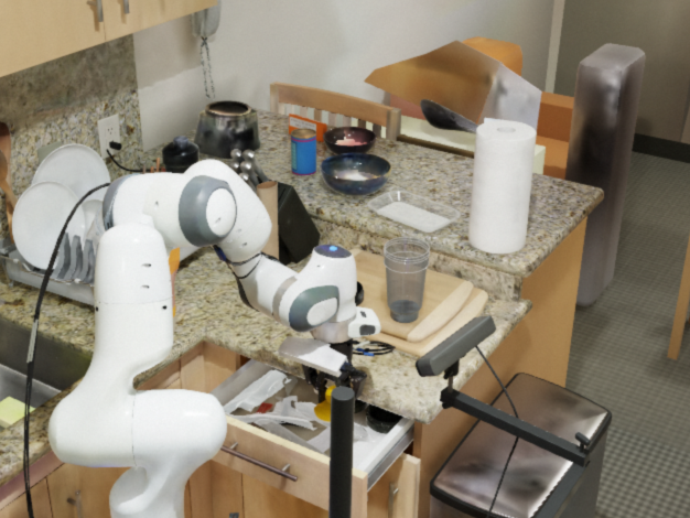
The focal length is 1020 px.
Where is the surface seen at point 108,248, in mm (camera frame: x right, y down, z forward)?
(-330, -15, 1423)

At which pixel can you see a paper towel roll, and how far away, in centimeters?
(503,148), 223.9 centimeters

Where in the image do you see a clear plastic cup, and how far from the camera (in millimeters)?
(406, 302), 2208 millimeters

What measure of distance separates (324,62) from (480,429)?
1.734 meters

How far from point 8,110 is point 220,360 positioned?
31.07 inches

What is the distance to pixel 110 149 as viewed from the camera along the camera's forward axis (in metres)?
2.752

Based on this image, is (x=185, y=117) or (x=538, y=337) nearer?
(x=538, y=337)

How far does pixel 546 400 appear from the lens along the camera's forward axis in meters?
2.399

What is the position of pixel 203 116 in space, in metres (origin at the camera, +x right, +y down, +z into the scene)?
(-0.398, -0.401, 2.856)

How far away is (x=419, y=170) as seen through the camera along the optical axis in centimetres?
279.5

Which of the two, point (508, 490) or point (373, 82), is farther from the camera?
point (373, 82)

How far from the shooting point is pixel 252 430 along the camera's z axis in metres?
2.033

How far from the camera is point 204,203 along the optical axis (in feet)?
4.736

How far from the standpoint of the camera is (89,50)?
2.601 metres

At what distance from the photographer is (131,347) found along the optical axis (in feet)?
4.682

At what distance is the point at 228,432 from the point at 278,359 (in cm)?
20.5

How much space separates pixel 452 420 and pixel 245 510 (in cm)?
60.7

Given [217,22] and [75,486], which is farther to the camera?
[217,22]

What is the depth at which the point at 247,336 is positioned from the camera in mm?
2256
